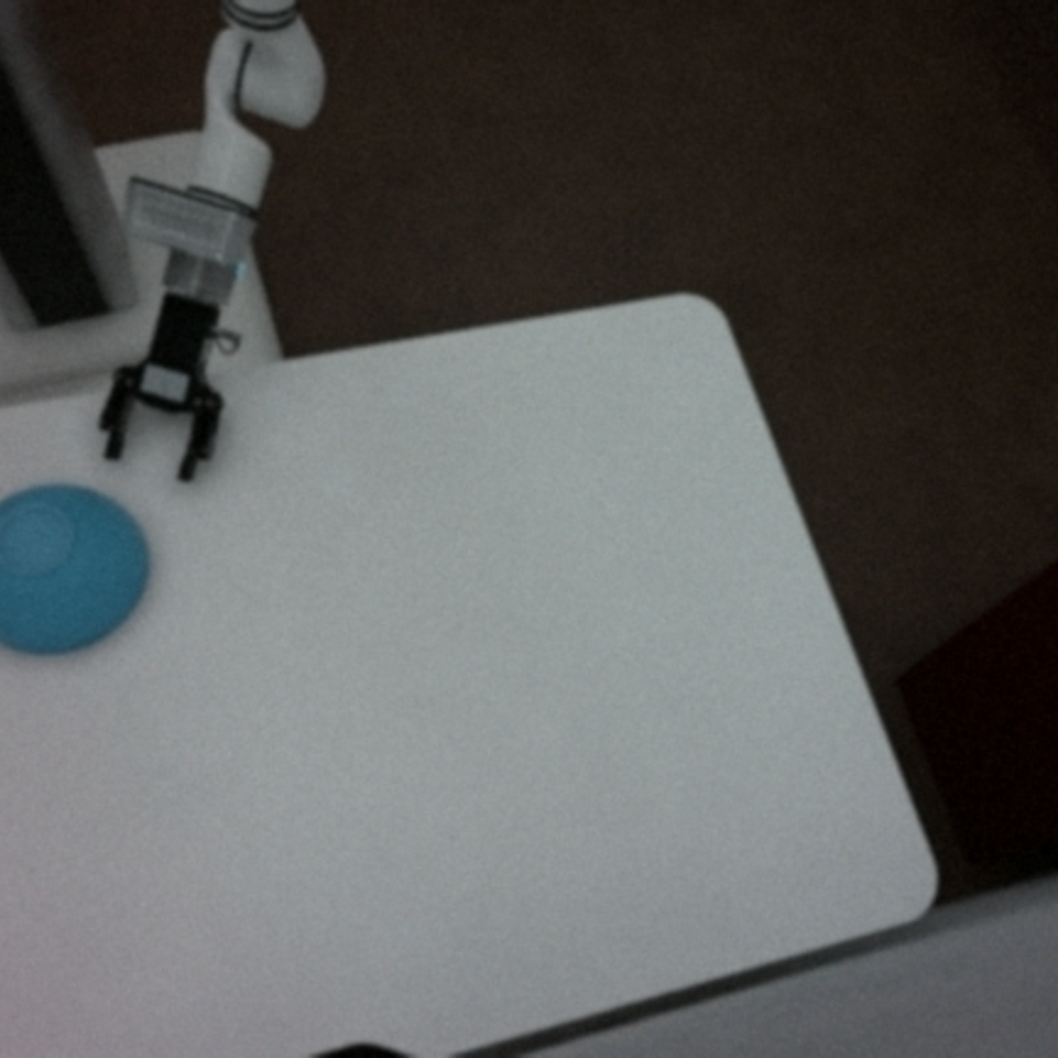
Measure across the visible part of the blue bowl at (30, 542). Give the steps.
Actual size: about 13.8 cm
Edges: (53, 483), (53, 655)
Apparent size = 655 - 483 = 172 px
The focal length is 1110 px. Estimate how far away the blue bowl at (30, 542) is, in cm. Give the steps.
Depth = focal length * actual size / apparent size = 1110 * 13.8 / 172 = 89.1 cm
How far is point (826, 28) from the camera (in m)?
2.321
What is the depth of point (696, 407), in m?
1.038
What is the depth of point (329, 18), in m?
2.202
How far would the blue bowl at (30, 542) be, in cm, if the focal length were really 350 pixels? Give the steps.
Depth = focal length * actual size / apparent size = 350 * 13.8 / 172 = 28.1 cm
